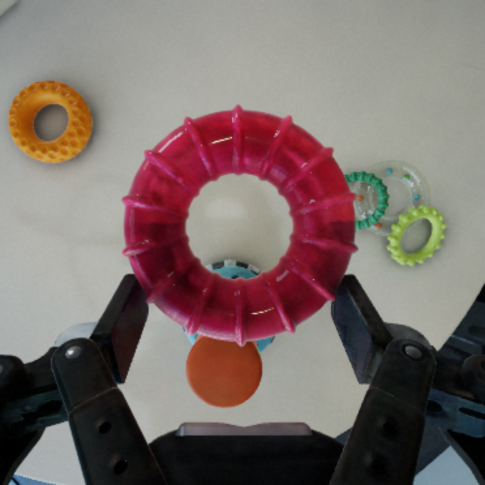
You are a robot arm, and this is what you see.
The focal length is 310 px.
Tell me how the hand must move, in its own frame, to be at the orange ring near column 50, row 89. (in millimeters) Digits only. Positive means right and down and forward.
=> [-199, -69, 258]
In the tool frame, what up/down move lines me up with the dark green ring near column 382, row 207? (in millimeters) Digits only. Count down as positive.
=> 38
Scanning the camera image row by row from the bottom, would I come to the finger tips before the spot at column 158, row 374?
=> no
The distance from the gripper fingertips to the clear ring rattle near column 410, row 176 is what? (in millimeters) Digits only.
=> 284
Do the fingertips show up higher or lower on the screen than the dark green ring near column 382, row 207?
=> lower
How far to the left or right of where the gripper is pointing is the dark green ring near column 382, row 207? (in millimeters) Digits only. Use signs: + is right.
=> 151
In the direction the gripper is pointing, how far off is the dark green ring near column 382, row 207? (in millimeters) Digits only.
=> 183
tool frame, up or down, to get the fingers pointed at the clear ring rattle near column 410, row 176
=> down
